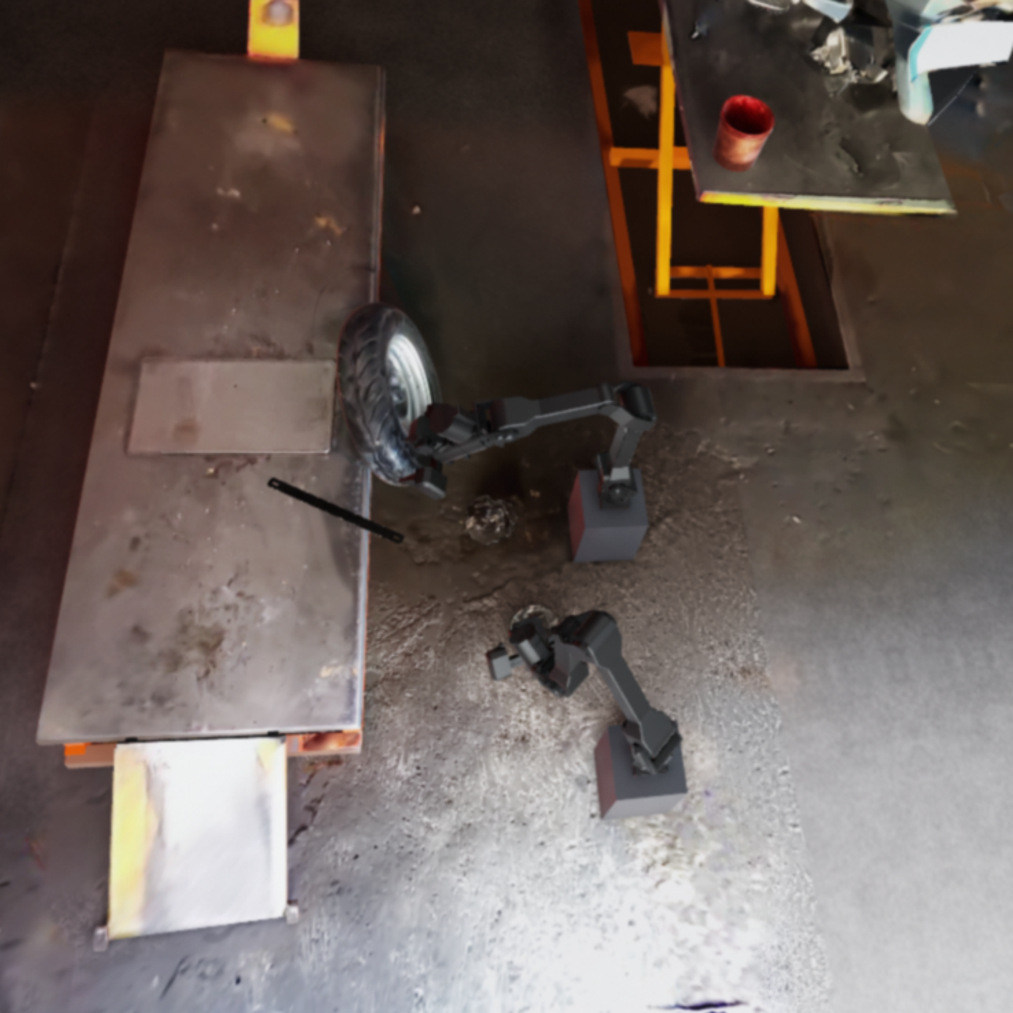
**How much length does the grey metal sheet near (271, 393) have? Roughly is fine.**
about 0.4 metres

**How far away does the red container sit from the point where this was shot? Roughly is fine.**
about 2.3 metres

